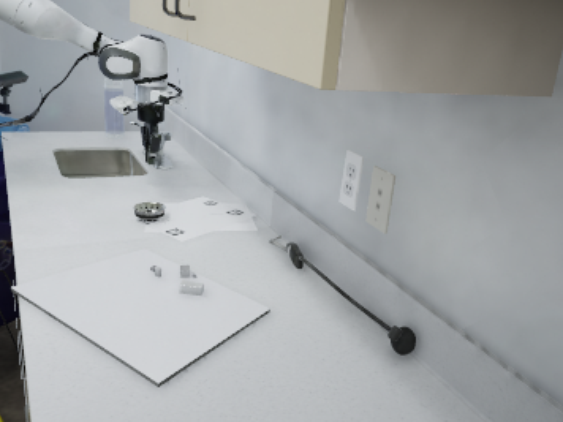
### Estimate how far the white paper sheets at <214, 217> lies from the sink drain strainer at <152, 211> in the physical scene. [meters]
0.16 meters.

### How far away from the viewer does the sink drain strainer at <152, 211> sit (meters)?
1.61 meters.

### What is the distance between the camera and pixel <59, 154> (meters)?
2.19 meters.

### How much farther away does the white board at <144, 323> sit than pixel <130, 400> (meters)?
0.19 meters.

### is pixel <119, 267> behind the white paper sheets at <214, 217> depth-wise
No.

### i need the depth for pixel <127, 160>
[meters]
2.29 meters.

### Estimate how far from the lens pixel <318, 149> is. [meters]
1.35 meters.

